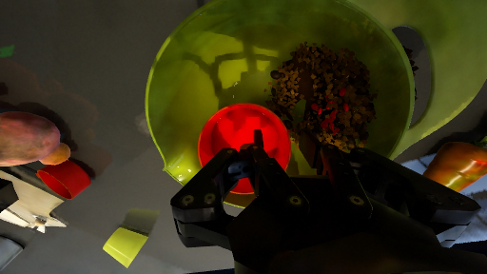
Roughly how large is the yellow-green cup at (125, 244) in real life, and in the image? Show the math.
Physical size: about 8.2 cm
Edge pixels: (112, 235), (137, 252)
Apparent size = sqrt((137 - 112)^2 + (252 - 235)^2) = 30 px
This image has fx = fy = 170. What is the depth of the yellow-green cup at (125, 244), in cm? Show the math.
Depth = focal length * physical size / apparent size = 170 * 8.2 / 30 = 46.5 cm
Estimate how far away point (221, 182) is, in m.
0.10
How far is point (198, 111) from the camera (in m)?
0.19
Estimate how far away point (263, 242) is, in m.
0.06
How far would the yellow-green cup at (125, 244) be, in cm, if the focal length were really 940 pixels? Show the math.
Depth = focal length * physical size / apparent size = 940 * 8.2 / 30 = 256.9 cm
